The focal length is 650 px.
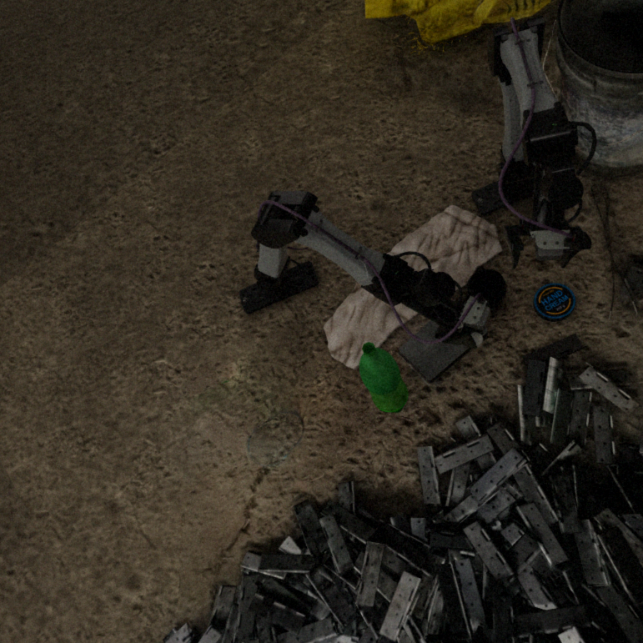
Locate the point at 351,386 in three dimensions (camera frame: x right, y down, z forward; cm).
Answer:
(6.9, 15.0, 148.8)

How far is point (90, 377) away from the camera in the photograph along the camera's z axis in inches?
65.67

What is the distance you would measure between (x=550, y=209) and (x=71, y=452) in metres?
1.224

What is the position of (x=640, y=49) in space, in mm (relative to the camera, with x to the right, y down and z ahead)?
(720, -613, 1506)

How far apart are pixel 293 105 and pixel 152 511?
1.164m

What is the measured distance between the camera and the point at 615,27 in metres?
1.468

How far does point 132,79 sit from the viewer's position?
2084 millimetres

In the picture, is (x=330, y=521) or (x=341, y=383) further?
(x=341, y=383)

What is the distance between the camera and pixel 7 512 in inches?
61.66

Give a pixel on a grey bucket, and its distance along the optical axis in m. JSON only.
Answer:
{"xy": [642, 7], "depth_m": 1.417}

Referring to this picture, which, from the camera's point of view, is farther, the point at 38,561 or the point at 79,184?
the point at 79,184

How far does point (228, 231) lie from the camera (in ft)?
5.747

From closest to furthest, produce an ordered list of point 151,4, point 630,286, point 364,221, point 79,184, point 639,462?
point 639,462 → point 630,286 → point 364,221 → point 79,184 → point 151,4

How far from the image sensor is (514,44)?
1196mm

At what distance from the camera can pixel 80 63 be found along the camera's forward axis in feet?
7.136

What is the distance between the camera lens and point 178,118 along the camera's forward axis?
6.449 feet

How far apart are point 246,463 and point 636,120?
3.605ft

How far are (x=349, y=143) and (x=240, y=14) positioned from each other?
657 mm
